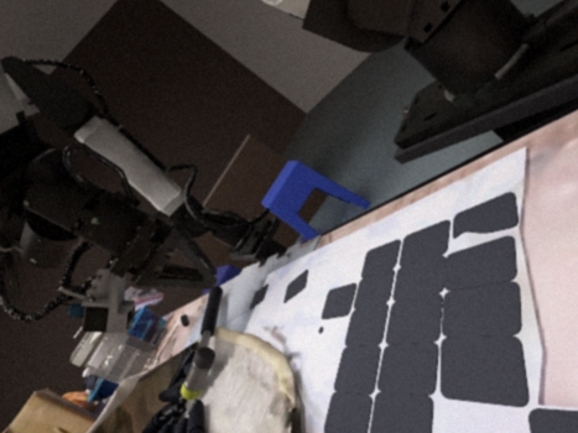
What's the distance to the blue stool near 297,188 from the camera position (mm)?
1767 millimetres

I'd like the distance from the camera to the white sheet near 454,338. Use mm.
157 millimetres

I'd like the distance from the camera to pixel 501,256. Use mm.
159 millimetres

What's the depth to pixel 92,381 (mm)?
955 millimetres

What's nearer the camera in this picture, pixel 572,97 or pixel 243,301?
pixel 572,97

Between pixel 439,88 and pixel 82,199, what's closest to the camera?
pixel 439,88

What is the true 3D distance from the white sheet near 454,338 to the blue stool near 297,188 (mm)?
1622 millimetres

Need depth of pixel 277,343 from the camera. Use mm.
315 millimetres

